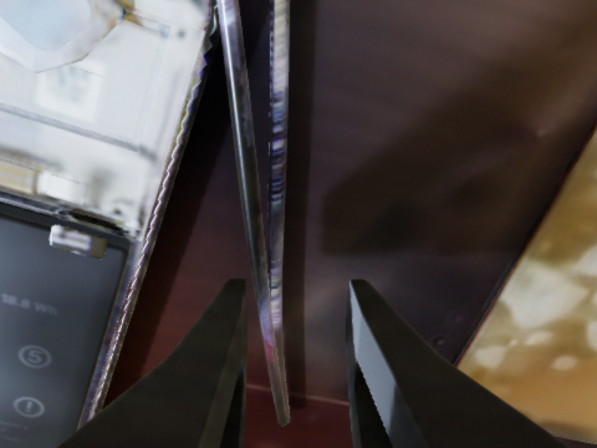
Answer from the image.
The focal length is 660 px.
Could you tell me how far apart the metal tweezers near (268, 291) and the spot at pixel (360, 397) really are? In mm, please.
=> Approx. 31 mm.
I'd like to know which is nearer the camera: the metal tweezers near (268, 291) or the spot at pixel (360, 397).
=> The spot at pixel (360, 397).
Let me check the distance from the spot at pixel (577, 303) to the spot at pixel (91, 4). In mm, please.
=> Approx. 109 mm.
